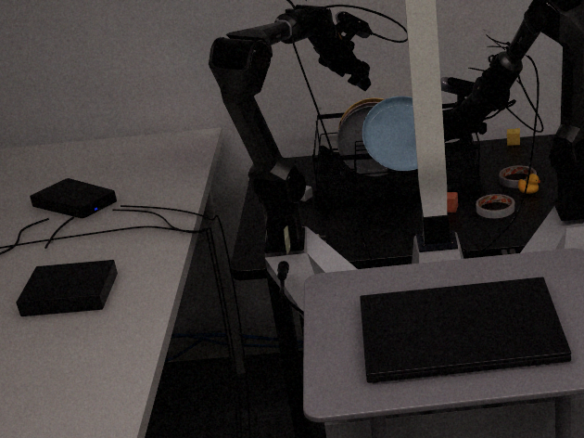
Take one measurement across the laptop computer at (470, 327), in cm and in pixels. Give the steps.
Real span ≈ 31.6 cm
Edge pixels: (363, 339), (558, 318)
Apparent span = √((558 − 363)² + (339 − 318)²) = 196 px
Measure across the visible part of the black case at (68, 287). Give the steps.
Real span ≈ 16.9 cm
Edge pixels: (22, 292), (112, 284)
Apparent span = √((112 − 22)² + (292 − 284)²) = 90 px
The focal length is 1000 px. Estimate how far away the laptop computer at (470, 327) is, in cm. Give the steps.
Depth = focal length × real span / apparent span = 1000 × 31.6 / 196 = 161.2 cm
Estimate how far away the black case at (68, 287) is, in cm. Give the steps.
Depth = focal length × real span / apparent span = 1000 × 16.9 / 90 = 187.8 cm
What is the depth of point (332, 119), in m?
2.713
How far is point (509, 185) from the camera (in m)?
2.436
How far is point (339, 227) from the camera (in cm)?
232.6
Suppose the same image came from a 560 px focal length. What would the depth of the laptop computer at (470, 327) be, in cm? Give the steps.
Depth = focal length × real span / apparent span = 560 × 31.6 / 196 = 90.3 cm
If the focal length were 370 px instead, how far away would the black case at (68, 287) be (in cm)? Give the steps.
Depth = focal length × real span / apparent span = 370 × 16.9 / 90 = 69.5 cm
